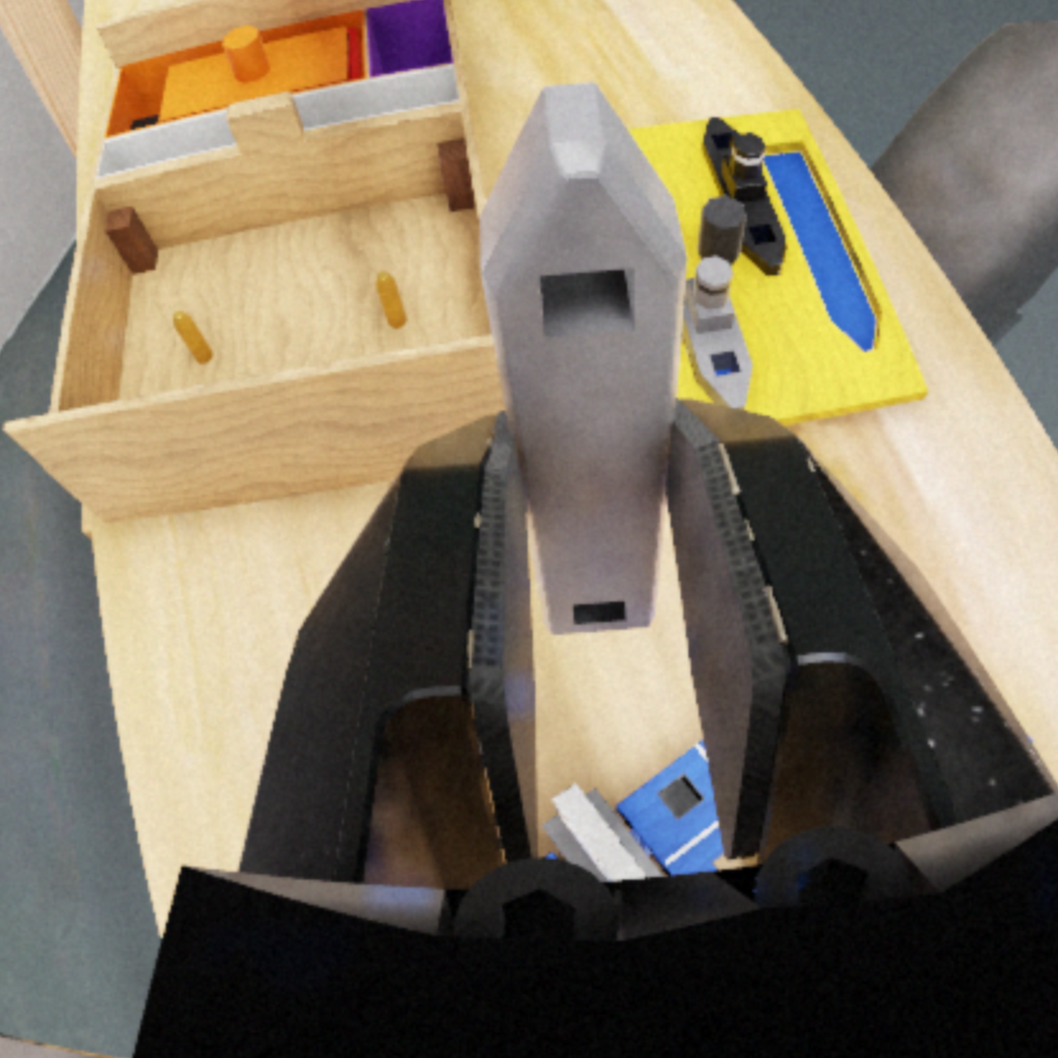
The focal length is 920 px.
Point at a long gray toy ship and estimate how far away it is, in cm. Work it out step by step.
Pixel: (592, 411)
Opposite edges: (497, 365), (680, 349)
Apparent size = sqrt((680 - 497)^2 + (365 - 349)^2) = 184 px
Real size ≈ 1.6 cm
Distance from the camera = focal length * real size / apparent size = 920 * 1.6 / 184 = 8.0 cm
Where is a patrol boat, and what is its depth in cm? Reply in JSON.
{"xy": [710, 294], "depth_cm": 25.5}
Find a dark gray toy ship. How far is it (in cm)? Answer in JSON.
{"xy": [766, 243], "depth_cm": 28.2}
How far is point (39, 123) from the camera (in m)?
1.123
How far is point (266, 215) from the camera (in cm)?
31.3
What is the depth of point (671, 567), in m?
0.245
